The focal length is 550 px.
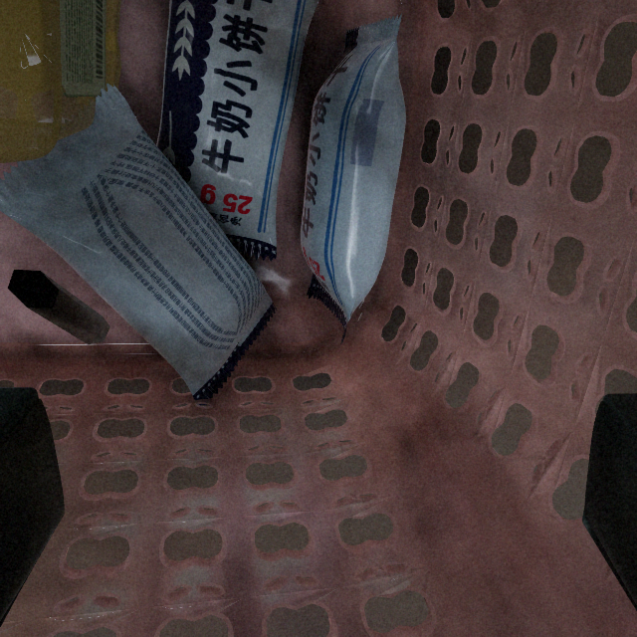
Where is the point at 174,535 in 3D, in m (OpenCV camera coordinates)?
(-0.066, 0.099, 0.253)

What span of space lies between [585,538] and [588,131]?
8.7 centimetres

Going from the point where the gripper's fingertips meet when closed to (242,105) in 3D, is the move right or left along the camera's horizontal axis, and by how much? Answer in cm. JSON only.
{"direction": "left", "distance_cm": 2.4}

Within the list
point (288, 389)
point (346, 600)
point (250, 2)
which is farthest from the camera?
point (288, 389)

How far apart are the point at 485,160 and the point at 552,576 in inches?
4.21

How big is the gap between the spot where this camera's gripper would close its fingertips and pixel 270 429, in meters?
0.17

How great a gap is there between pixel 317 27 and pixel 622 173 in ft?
0.38

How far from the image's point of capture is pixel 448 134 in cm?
17.4

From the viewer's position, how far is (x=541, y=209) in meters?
0.14

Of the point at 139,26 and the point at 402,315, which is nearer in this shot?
the point at 139,26

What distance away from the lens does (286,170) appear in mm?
200

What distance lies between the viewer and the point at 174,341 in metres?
0.17

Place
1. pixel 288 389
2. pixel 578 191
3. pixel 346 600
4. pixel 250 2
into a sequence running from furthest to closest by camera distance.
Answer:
1. pixel 578 191
2. pixel 288 389
3. pixel 250 2
4. pixel 346 600

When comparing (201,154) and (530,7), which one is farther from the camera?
(201,154)

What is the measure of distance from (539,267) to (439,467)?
61 mm

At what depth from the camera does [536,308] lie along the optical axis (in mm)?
138

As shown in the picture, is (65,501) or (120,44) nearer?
(65,501)

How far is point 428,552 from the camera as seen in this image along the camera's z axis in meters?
0.14

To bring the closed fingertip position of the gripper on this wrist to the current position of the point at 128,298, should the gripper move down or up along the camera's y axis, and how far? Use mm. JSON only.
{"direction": "up", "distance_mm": 18}

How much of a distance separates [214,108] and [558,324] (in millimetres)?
115

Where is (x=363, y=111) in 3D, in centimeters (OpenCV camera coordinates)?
(1.3, -5.8, 15.7)

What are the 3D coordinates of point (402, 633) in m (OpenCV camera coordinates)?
(0.018, 0.068, 0.120)

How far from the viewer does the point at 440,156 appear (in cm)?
17.9

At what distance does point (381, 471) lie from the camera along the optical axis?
6.43 inches

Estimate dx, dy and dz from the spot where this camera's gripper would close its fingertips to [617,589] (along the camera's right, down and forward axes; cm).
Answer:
(5.7, 4.0, 2.7)

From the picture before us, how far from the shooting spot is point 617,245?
0.376 feet

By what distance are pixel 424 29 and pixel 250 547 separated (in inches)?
6.65
